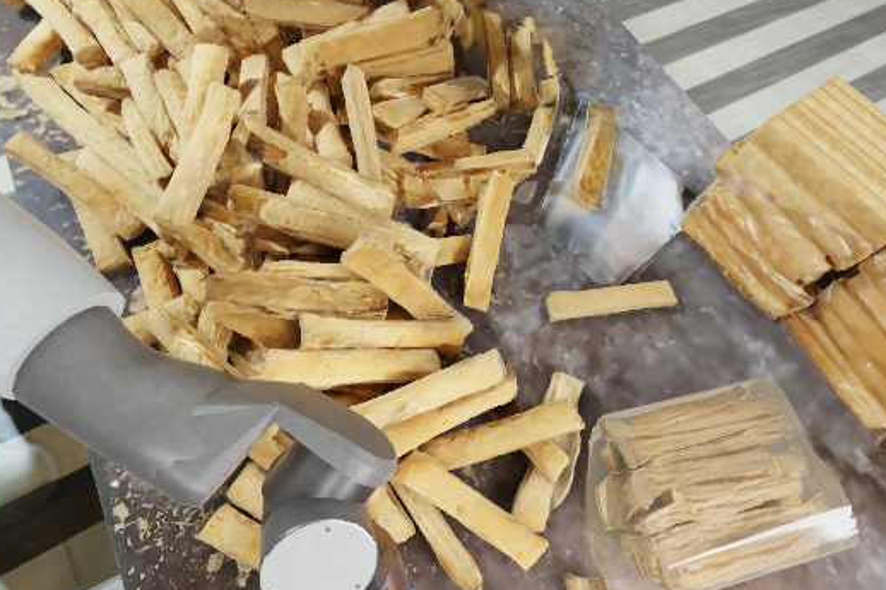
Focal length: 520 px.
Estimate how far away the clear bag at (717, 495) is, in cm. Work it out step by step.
Physical size ≈ 27.1 cm
Endpoints: (585, 527), (831, 469)
Apparent size = √((831 - 585)² + (527 - 469)²) = 253 px
Distance = focal length · physical size / apparent size = 520 · 27.1 / 253 = 55.7 cm
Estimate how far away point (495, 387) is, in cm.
55.5
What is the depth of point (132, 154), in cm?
62.2
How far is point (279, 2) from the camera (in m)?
0.676
